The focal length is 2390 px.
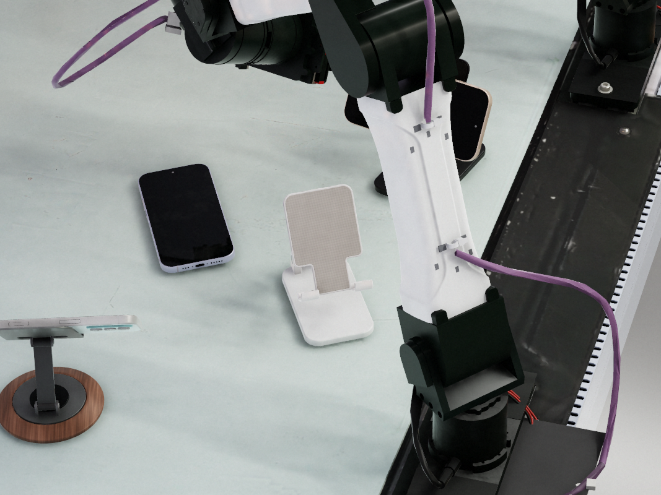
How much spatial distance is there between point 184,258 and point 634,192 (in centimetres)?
43.9

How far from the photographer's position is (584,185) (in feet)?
7.59

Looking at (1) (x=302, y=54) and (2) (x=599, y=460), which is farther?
(1) (x=302, y=54)

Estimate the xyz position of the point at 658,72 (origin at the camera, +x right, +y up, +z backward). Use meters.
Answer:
(0.336, 0.180, -2.454)

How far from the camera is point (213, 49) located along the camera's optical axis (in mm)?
2119

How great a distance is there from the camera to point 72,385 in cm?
210.5

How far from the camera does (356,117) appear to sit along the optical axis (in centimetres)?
231.5

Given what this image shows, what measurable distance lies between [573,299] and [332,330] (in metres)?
0.22

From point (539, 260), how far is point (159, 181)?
381 millimetres

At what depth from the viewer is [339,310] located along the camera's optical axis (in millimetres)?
2175

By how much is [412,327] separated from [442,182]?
13.5 centimetres

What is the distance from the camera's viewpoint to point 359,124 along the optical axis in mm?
2313

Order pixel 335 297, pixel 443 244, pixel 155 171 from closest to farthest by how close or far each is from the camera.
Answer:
pixel 443 244
pixel 335 297
pixel 155 171

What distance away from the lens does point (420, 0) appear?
1861 millimetres

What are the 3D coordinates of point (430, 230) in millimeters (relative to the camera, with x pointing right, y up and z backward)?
(79, 14, -1902)

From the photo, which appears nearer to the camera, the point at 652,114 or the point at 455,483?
the point at 455,483

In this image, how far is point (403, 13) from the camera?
6.070 ft
